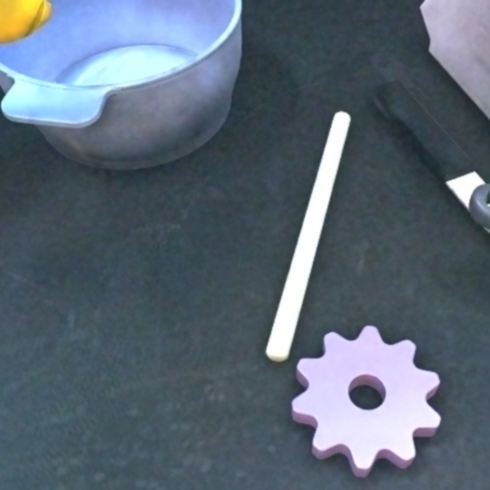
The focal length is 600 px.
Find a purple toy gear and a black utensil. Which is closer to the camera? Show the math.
Purple toy gear: at (376, 433), depth: about 20.3 cm
Black utensil: at (414, 132), depth: about 29.4 cm
Depths: 20.3 < 29.4
Closer to the camera: purple toy gear
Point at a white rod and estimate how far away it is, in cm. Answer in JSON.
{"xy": [285, 328], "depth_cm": 22.8}
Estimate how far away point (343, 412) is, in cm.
20.7
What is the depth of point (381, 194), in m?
0.284
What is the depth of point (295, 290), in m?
0.238
